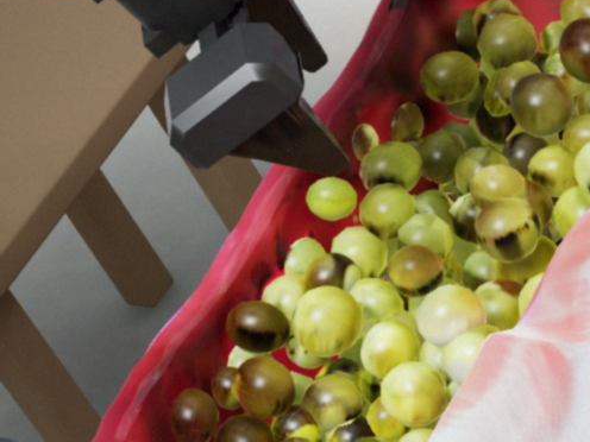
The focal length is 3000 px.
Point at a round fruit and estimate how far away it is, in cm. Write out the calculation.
Location: (501, 231)
Opposite edges: (485, 206), (531, 252)
Span in pixels = √((531 - 485)² + (252 - 206)²) = 65 px
Real span ≈ 3.2 cm
Depth = focal length · real span / span in pixels = 3000 · 3.2 / 65 = 147.7 cm
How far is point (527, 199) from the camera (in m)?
1.51
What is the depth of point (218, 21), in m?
1.36
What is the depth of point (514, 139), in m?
1.58
